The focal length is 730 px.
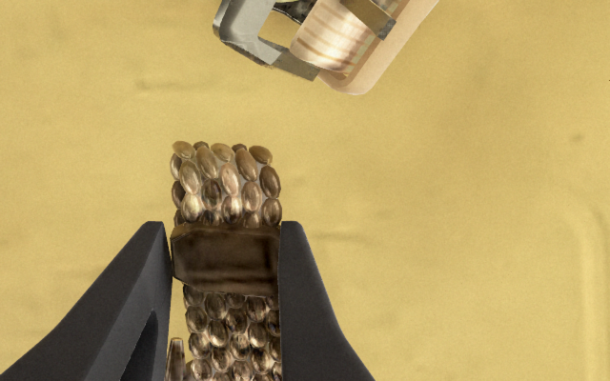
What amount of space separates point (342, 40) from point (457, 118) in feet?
0.25

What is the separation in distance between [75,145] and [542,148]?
111 millimetres

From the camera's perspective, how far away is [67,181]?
17.8 centimetres

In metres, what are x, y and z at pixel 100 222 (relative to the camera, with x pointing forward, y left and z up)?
(0.181, 0.051, -0.008)

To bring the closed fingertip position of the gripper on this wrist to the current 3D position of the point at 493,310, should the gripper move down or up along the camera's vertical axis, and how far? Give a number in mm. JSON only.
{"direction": "down", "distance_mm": 21}

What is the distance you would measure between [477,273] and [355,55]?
94 mm

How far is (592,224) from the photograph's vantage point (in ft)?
0.58

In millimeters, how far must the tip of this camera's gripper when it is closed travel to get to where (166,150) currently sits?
53

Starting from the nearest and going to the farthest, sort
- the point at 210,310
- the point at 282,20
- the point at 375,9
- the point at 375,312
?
the point at 375,9 < the point at 210,310 < the point at 282,20 < the point at 375,312

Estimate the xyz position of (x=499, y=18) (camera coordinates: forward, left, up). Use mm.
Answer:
(160, -43, 38)

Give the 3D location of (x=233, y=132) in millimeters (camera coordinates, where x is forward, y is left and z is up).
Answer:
(172, 17, 14)

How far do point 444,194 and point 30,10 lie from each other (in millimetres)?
105

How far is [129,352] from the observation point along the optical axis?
0.10 m

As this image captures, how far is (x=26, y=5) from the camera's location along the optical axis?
0.16m

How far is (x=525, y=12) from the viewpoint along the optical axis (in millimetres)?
160

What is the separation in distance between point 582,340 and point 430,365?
1.56 inches

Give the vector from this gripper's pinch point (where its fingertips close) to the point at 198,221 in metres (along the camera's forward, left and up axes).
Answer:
(-0.006, 0.004, 0.004)

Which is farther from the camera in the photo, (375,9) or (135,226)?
(135,226)

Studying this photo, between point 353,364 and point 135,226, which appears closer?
point 353,364

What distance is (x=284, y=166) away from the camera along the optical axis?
0.571 feet

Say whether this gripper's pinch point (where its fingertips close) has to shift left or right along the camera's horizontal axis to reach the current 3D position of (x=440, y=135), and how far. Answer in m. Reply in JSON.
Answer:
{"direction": "right", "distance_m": 0.046}

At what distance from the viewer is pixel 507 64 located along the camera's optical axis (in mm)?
164

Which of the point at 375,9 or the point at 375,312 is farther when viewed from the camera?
the point at 375,312

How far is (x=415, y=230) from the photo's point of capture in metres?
0.18

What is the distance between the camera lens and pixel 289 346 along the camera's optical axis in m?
0.09

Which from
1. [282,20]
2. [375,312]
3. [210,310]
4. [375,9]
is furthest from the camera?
[375,312]
